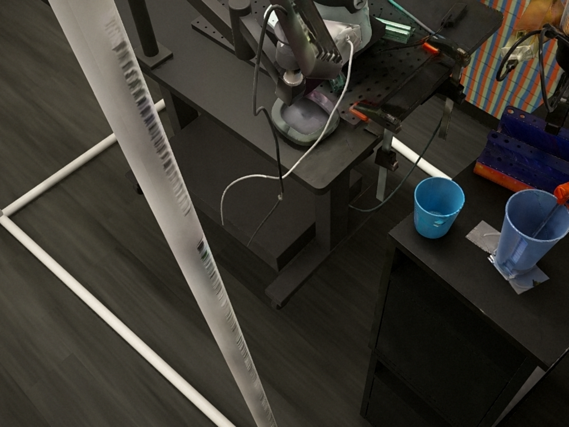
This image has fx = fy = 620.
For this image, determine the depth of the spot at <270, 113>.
1.19 meters from the camera.
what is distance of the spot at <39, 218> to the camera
The camera is 2.28 meters from the spot at <39, 218>.
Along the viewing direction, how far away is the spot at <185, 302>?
2.06 meters.
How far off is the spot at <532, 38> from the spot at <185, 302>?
They're about 1.49 meters apart.
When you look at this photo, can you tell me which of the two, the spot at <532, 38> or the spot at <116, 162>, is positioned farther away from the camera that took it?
The spot at <116, 162> is further.
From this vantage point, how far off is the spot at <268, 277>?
Depth: 2.10 meters.
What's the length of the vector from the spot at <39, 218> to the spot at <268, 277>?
It comes to 0.89 meters.
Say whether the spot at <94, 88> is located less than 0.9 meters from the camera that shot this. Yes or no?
Yes
